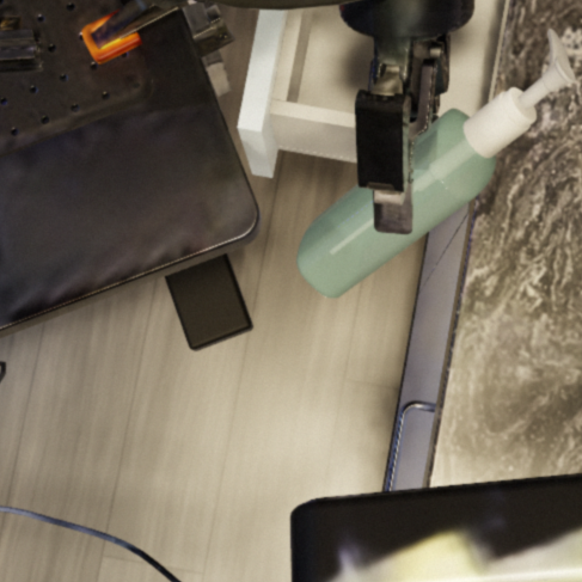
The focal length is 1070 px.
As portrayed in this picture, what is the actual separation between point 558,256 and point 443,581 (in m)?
0.498

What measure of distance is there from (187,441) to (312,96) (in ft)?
2.479

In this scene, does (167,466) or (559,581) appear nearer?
(559,581)

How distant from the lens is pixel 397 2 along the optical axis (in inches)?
21.89

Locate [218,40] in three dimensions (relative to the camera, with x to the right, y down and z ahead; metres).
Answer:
(-0.062, -0.214, 0.931)

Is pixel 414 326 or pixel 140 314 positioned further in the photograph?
pixel 140 314

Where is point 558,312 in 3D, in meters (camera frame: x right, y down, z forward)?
(0.194, 0.015, 0.766)

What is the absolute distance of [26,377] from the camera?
161.1 cm

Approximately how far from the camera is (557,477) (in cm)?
32.0

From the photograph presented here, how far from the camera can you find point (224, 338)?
151.3cm

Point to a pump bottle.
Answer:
(348, 238)

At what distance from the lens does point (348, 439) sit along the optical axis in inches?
62.08

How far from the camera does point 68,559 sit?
157.3 centimetres

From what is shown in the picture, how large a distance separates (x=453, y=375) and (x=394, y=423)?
0.768 metres

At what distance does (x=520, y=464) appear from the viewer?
753 millimetres

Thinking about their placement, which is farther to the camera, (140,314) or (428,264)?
(140,314)

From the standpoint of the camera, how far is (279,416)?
5.203 feet

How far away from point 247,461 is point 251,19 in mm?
674
